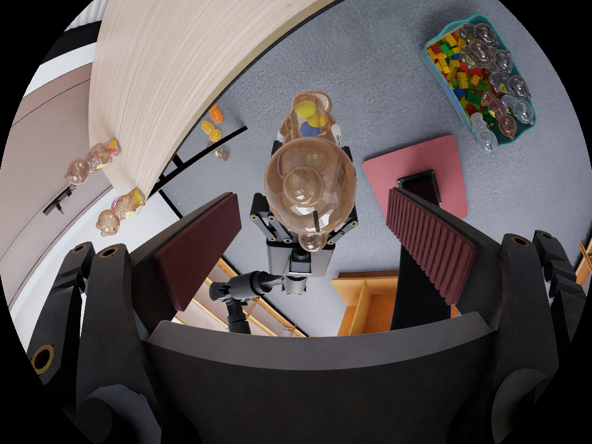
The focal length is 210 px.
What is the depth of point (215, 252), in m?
0.083
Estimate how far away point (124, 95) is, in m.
0.268
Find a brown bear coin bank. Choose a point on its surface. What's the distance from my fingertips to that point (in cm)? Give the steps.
Where the fingertips would meet: at (313, 202), depth ≈ 12.4 cm
Brown bear coin bank: at (326, 181), depth ≈ 12.5 cm
Ahead = object depth − fingertip depth = 12.5 − 12.4 = 0.1 cm
Right of the fingertips ≈ 0.9 cm
Down from the fingertips ≈ -1.3 cm
Straight-line distance = √(ahead² + right² + down²) = √(0.1² + 0.9² + (-1.3)²) = 1.6 cm
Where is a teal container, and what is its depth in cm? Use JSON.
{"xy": [433, 39], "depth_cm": 33.1}
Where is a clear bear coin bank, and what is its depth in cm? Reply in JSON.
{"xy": [487, 146], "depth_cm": 41.5}
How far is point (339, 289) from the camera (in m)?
1.621
